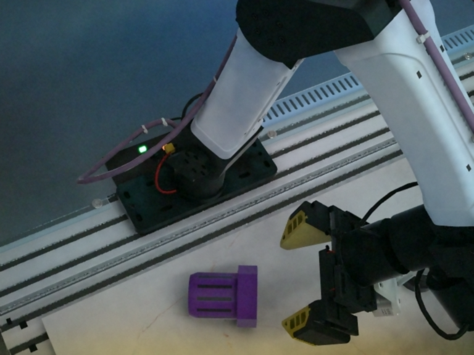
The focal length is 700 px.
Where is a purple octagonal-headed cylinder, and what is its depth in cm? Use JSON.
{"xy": [216, 299], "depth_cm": 76.5}
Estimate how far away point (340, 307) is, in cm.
68.0
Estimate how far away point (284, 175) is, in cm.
92.8
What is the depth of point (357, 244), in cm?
67.0
